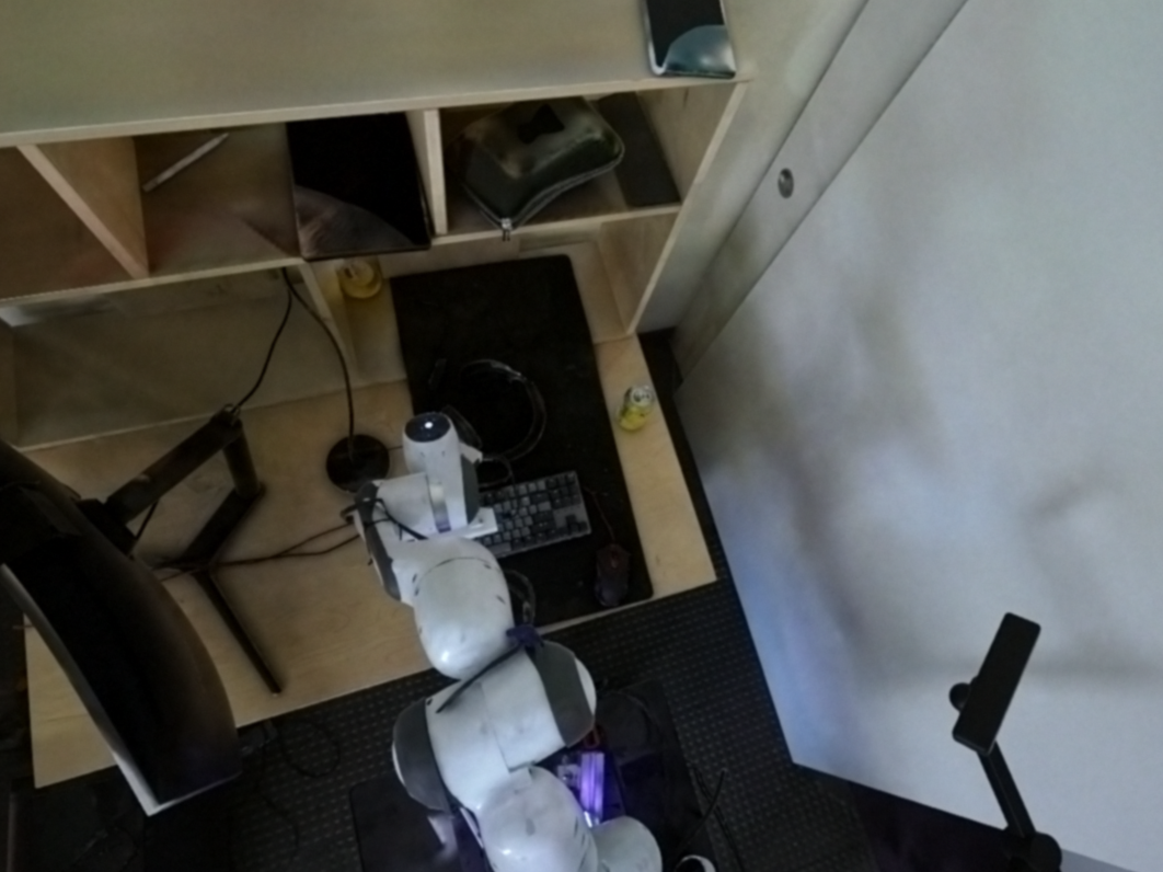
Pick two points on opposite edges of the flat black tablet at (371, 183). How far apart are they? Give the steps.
Real span ≈ 17.8 cm
Opposite edges: (293, 193), (420, 178)
Span in the image = √((420 - 293)² + (193 - 178)²) = 128 px
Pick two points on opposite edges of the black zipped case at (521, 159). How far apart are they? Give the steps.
Real span ≈ 22.5 cm
Opposite edges: (468, 197), (594, 108)
Span in the image = √((594 - 468)² + (197 - 108)²) = 154 px
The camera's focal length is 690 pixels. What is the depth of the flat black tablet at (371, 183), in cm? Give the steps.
Depth = focal length × real span / span in the image = 690 × 17.8 / 128 = 96.0 cm
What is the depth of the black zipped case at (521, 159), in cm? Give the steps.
Depth = focal length × real span / span in the image = 690 × 22.5 / 154 = 100.8 cm
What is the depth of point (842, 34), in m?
1.272
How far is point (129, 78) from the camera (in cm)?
70.5
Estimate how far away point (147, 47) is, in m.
0.720
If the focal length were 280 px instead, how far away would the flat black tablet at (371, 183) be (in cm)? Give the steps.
Depth = focal length × real span / span in the image = 280 × 17.8 / 128 = 38.9 cm
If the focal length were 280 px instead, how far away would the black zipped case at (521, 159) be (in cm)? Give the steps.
Depth = focal length × real span / span in the image = 280 × 22.5 / 154 = 40.9 cm
